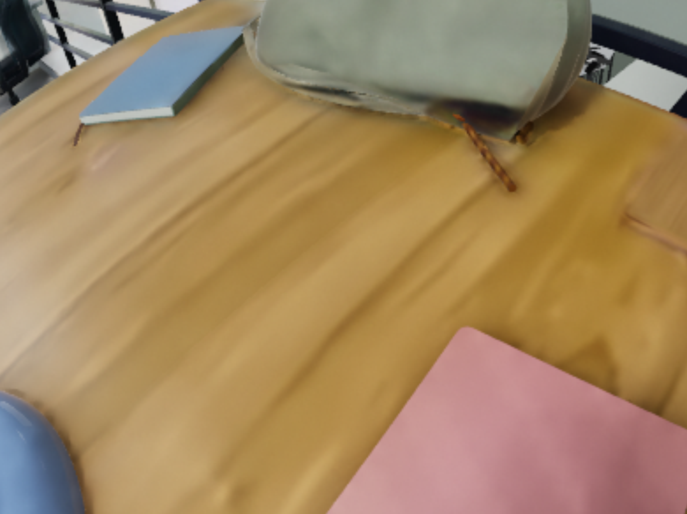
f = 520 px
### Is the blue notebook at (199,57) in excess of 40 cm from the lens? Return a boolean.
true

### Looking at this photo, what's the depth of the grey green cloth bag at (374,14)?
40.7 cm

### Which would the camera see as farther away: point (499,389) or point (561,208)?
point (561,208)

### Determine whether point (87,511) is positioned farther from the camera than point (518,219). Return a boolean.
false

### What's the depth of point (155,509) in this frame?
23.8 cm

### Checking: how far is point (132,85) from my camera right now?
57.9 cm

